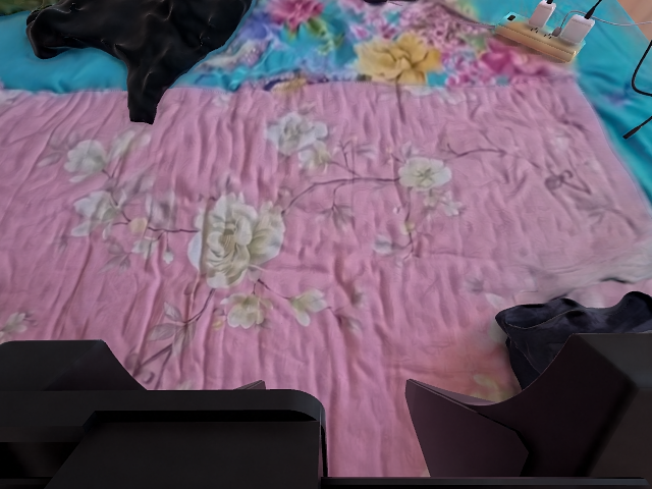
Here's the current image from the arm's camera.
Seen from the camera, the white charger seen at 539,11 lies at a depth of 62 cm.
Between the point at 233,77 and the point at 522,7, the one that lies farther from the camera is the point at 522,7.
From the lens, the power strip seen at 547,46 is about 63 cm away.
